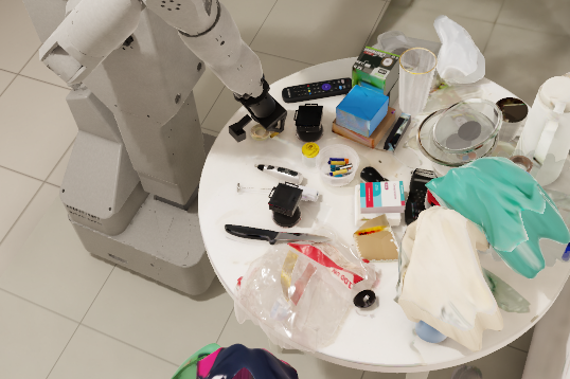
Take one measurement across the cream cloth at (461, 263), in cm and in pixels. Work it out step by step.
Real size ≈ 22.2 cm
Edges: (431, 326), (480, 225)
Size in pixels = √((480 − 431)² + (326 − 225)²) = 112 px
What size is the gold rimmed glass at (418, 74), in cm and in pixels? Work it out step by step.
Real size ≈ 16.6 cm
Edges: (418, 47), (418, 113)
Size in pixels = 113 − 47 = 66 px
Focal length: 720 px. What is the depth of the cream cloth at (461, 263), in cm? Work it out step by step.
Depth = focal length × real size / size in pixels = 720 × 22.2 / 112 = 142.7 cm
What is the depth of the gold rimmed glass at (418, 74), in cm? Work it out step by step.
Depth = focal length × real size / size in pixels = 720 × 16.6 / 66 = 181.1 cm
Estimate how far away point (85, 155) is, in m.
2.27
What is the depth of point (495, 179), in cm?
140.1
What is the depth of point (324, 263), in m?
1.56
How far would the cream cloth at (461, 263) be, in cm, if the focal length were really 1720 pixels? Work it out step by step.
Depth = focal length × real size / size in pixels = 1720 × 22.2 / 112 = 340.9 cm
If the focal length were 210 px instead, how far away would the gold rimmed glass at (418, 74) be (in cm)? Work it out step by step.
Depth = focal length × real size / size in pixels = 210 × 16.6 / 66 = 52.8 cm
